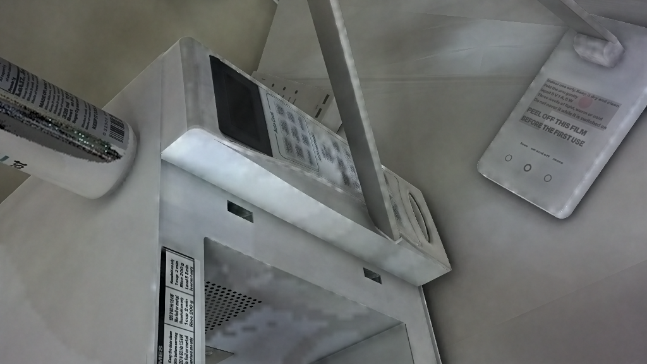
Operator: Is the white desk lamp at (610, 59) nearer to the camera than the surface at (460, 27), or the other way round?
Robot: white desk lamp at (610, 59)
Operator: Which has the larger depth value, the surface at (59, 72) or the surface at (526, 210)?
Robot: surface at (59, 72)
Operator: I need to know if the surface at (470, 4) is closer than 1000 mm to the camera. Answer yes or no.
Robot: Yes
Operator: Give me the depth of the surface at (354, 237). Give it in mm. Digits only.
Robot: 515
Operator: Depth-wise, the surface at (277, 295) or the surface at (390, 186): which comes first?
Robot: surface at (277, 295)
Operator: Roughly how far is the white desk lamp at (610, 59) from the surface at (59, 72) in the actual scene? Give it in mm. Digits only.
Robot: 617
